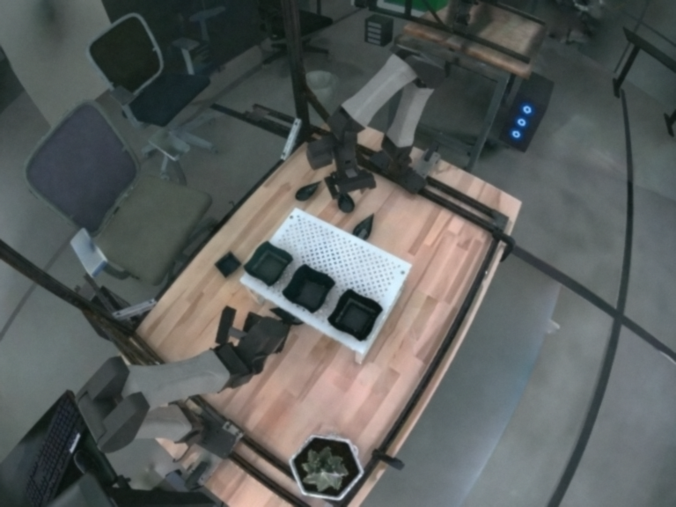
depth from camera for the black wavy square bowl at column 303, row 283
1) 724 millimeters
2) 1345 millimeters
1) 724 millimeters

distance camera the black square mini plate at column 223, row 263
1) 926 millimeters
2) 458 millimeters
1) 926 millimeters

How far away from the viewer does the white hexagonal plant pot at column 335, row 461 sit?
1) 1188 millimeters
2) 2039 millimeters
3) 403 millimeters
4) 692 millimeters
3) 403 millimeters

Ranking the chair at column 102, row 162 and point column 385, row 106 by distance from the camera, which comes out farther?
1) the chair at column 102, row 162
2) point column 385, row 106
2) point column 385, row 106

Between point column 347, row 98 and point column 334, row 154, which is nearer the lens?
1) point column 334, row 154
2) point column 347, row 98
1) point column 334, row 154

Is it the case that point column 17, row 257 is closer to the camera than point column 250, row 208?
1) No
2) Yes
2) Yes

